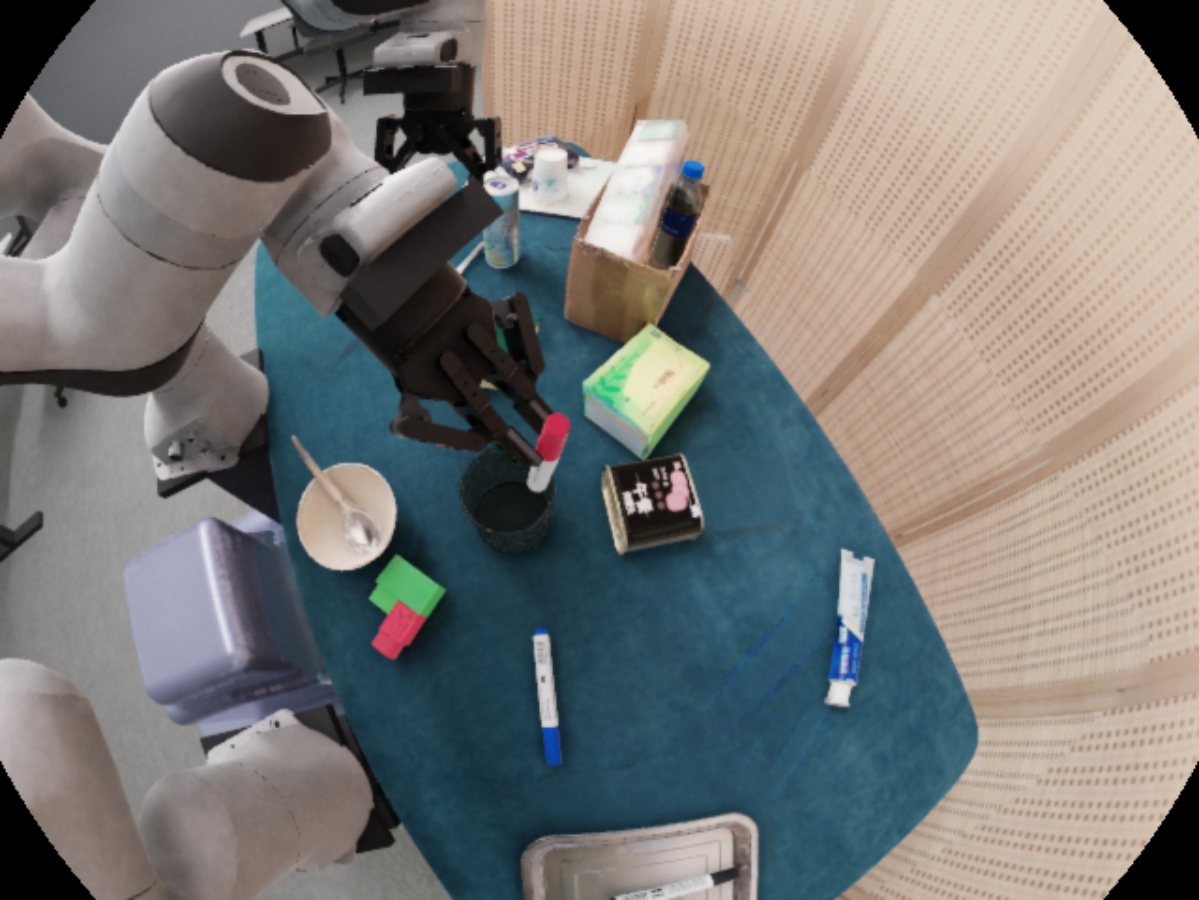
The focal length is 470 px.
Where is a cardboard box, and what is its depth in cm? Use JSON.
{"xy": [615, 299], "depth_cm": 55.6}
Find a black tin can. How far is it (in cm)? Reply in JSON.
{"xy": [669, 503], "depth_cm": 47.8}
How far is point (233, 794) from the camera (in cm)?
19.0
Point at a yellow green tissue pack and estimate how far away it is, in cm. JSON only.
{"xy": [630, 405], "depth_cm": 52.1}
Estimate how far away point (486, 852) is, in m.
0.349
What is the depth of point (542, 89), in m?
1.130
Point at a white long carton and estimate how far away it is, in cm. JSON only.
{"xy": [611, 225], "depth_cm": 52.6}
